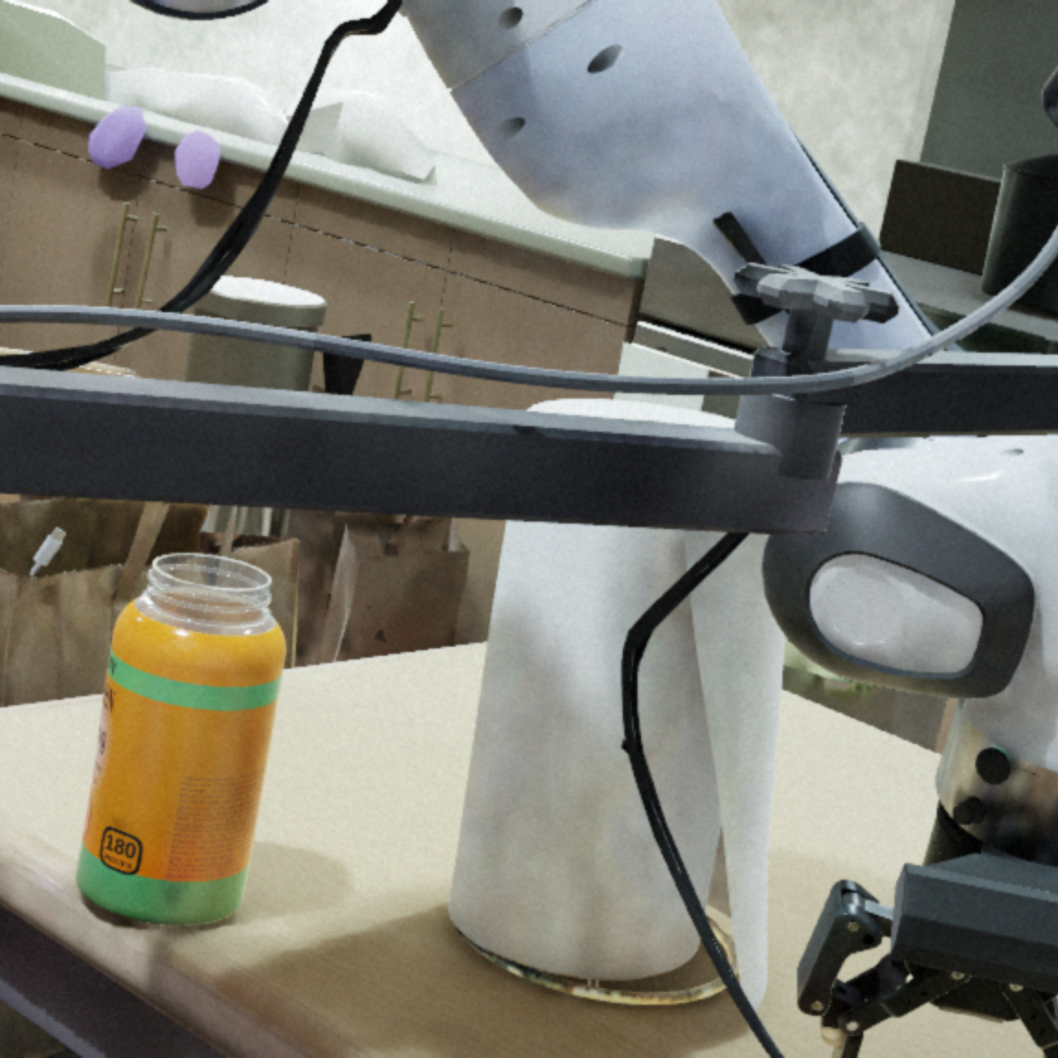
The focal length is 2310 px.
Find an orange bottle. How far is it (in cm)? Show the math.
Position in the image: (212, 779)
Endpoints: (152, 923), (214, 556)
Apparent span = √((214 − 152)² + (923 − 556)²) = 372 px
Physical span ≈ 19.1 cm
Distance = focal length × physical span ÷ apparent span = 2310 × 19.1 ÷ 372 = 118.6 cm
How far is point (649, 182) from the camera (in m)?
0.912
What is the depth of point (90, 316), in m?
0.554
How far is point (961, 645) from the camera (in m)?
0.918
